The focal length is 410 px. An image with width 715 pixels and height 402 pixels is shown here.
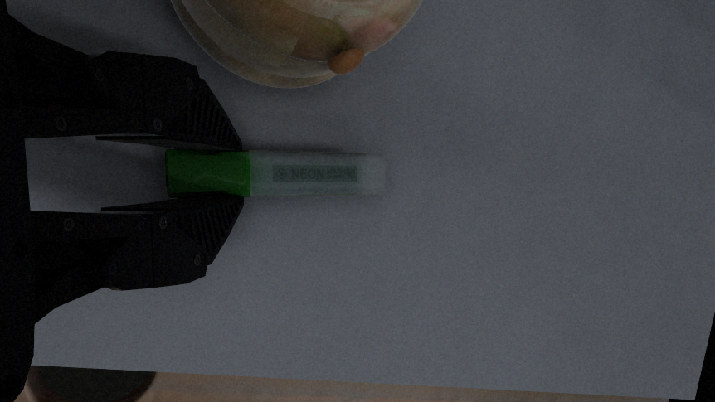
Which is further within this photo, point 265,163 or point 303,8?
point 265,163

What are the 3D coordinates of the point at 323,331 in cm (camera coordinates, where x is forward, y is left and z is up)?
(24.9, 2.0, -8.1)

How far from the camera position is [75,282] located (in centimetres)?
10.5

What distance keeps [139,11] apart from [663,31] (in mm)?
411

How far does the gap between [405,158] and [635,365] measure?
12.50 inches

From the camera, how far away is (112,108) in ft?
0.383

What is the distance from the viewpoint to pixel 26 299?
0.232ft

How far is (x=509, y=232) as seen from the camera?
0.302 meters

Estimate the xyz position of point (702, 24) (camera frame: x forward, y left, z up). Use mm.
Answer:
(379, -327, 167)

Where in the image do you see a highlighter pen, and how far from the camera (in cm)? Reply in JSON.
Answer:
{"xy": [355, 180], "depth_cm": 22.3}

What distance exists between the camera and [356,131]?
0.249m

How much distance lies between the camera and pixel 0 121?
67 millimetres

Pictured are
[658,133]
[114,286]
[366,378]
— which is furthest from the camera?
[658,133]

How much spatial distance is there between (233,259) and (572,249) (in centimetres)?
26.8

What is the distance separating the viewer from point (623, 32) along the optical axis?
33.7 cm

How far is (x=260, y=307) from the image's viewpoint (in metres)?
0.233

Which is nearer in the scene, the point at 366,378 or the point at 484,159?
the point at 366,378

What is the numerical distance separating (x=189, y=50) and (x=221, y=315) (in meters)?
0.140
